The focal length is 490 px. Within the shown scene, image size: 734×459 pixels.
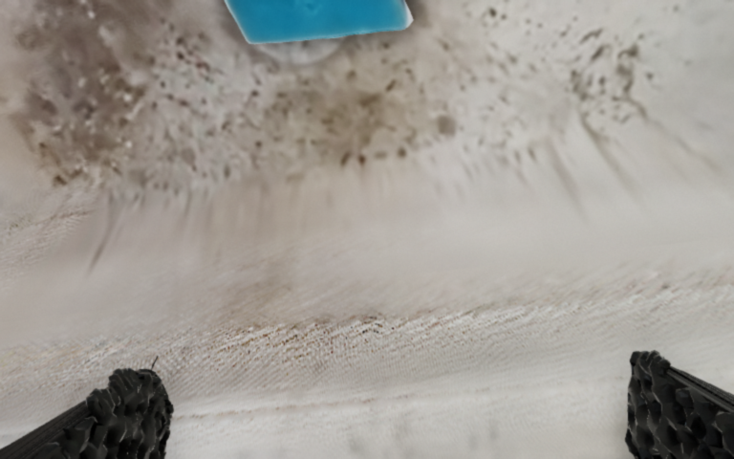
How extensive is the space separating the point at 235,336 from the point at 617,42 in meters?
0.217

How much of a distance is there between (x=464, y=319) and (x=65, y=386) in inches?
4.63

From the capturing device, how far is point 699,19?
0.220 m

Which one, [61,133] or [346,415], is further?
[61,133]

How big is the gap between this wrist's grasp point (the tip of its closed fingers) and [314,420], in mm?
36

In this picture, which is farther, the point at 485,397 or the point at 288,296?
the point at 288,296

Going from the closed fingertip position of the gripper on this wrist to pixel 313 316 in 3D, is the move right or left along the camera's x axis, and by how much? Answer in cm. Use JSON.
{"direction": "left", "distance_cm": 2.2}

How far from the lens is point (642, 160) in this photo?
0.216 m

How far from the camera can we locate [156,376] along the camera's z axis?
95 millimetres

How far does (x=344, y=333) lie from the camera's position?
145 mm

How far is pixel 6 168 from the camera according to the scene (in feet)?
0.821

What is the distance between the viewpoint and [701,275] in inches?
5.72

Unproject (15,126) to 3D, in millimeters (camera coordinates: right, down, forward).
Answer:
(-177, -52, 248)

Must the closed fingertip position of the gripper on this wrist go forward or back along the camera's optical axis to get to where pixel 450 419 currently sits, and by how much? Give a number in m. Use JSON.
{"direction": "forward", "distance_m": 0.021}

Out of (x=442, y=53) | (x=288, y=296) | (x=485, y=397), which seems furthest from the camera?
(x=442, y=53)

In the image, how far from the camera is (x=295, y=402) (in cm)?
13.0

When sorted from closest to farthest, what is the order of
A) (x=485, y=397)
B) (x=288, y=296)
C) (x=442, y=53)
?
(x=485, y=397), (x=288, y=296), (x=442, y=53)

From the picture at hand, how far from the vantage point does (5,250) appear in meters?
0.223

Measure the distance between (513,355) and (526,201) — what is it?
0.085m

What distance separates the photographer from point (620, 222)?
0.578ft

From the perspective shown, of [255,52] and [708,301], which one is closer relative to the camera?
[708,301]

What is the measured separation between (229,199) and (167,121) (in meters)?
0.057

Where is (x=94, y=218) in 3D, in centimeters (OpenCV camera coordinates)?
(-13.3, -0.5, 23.8)

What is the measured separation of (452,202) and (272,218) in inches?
3.07

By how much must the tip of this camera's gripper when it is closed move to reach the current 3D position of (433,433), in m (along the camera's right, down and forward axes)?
(0.011, 0.017, 0.020)

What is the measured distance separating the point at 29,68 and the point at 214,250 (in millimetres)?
141

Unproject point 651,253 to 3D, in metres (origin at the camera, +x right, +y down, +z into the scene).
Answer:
(0.091, 0.008, 0.158)
